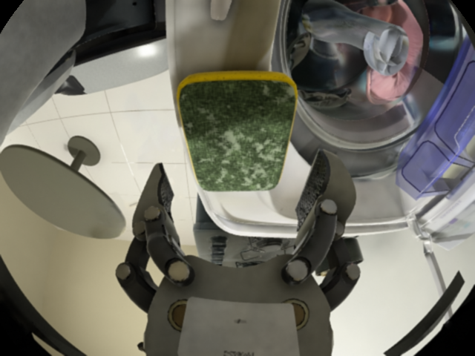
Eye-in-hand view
Relative to the jaws, the side-to-side position of the beige printed cloth at pixel (335, 101) is 23 centimeters to the right.
Relative to the jaws, the side-to-side position of the surface at (381, 188) is 28 centimeters to the right.
Relative to the jaws, the side-to-side position of the surface at (390, 119) is 33 centimeters to the right.
For the fingertips to be even with the beige printed cloth at pixel (335, 101), the arm must advance 28 centimeters.
Measured against the claw, the surface at (208, 20) lies left.
The remaining forward travel before the fingers are even with the surface at (208, 20) is 2 centimeters.
The along-axis distance from the fingertips to the surface at (381, 188) works out to 8 centimeters.
